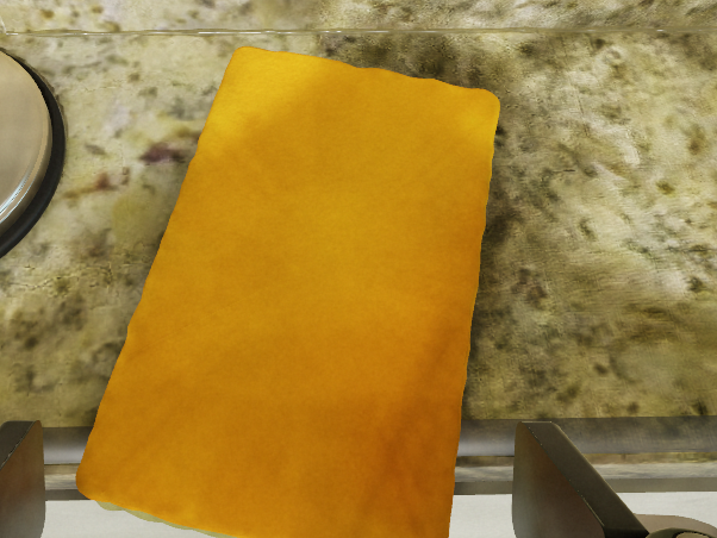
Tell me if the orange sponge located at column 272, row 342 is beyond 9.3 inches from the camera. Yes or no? no
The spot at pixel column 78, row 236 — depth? Maybe 6.9 inches.
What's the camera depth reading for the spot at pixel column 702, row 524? Close to 4.5 inches.
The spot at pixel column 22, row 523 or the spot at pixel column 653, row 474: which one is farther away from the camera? The spot at pixel column 653, row 474, it's more distant.
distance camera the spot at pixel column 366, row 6 Estimated at 8.1 inches.
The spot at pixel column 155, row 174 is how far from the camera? The depth is 7.3 inches.
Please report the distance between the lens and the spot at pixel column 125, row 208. Roughly 7.1 inches.
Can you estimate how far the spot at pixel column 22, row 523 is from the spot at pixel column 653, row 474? Close to 5.4 inches.
